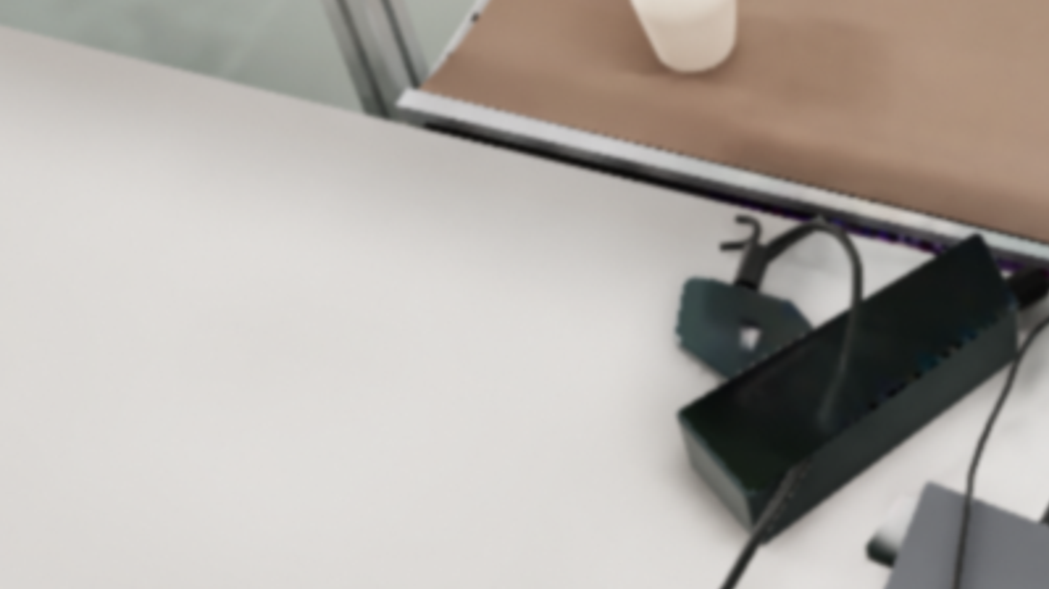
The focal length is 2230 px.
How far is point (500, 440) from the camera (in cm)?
133.0
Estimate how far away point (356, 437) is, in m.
1.344
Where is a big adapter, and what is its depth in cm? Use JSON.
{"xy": [740, 424], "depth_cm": 125.1}
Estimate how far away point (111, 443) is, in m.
1.366
